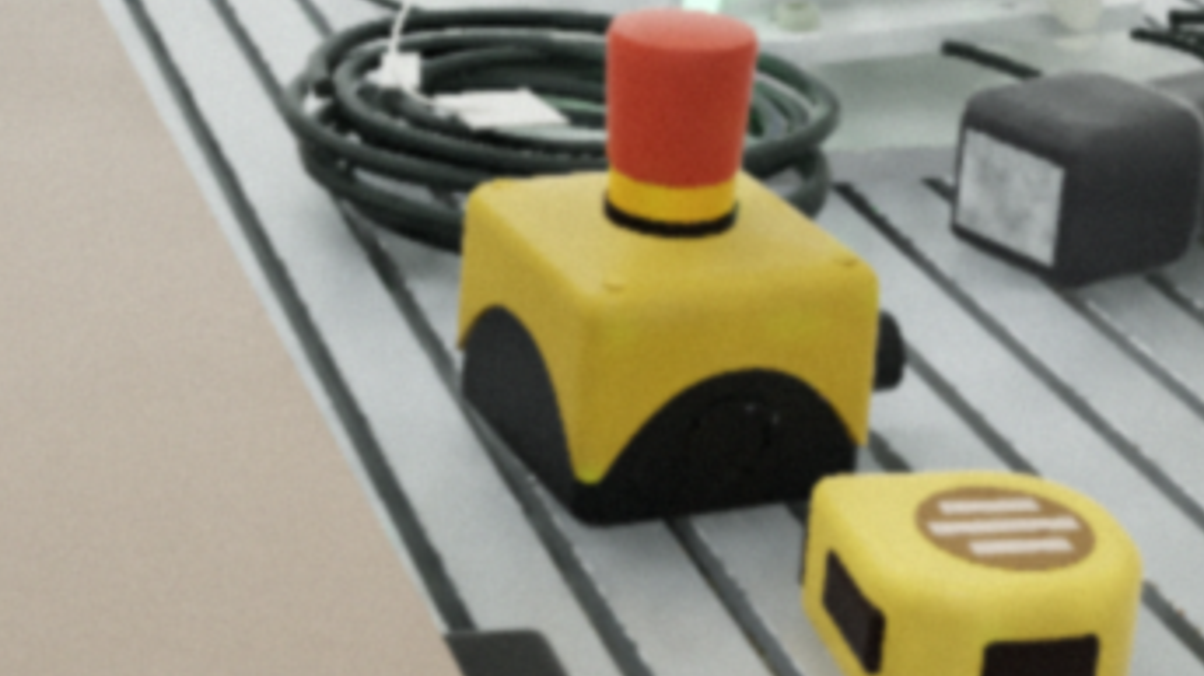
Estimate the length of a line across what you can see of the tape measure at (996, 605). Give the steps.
Physical size ≈ 7.0 cm
Edges: (801, 605), (1141, 605)
Size in the image = 1141 − 801 = 340 px
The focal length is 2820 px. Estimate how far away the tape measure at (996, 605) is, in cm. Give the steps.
Depth = focal length × physical size / size in the image = 2820 × 7.0 / 340 = 58.1 cm
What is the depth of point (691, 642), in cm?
57.5
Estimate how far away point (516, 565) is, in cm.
60.4
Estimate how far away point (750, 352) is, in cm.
61.6
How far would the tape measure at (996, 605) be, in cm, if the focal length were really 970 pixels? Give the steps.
Depth = focal length × physical size / size in the image = 970 × 7.0 / 340 = 20.0 cm
